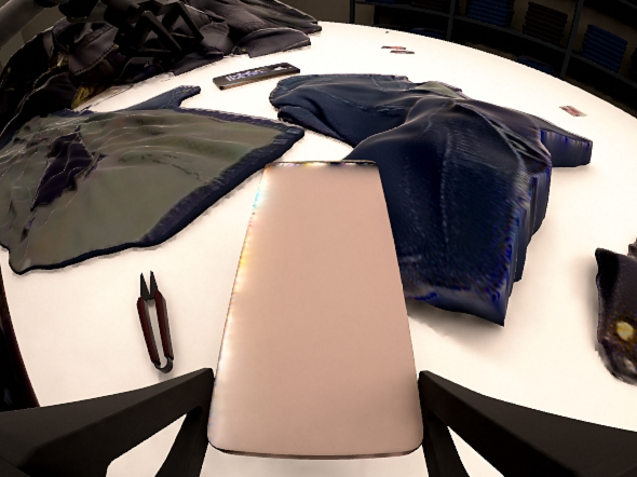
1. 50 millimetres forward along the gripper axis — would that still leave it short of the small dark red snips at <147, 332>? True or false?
True
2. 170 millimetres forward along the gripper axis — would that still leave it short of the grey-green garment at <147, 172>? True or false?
True
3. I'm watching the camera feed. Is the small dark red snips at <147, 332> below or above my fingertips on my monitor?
Above
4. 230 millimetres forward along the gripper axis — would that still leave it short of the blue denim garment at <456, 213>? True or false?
False
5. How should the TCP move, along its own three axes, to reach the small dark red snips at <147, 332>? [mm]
left by 118 / down by 27 / forward by 81
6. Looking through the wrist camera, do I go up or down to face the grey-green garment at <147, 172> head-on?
up
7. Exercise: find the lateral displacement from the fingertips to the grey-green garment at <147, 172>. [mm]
left by 195
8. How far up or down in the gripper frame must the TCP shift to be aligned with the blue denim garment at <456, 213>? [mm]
up by 48
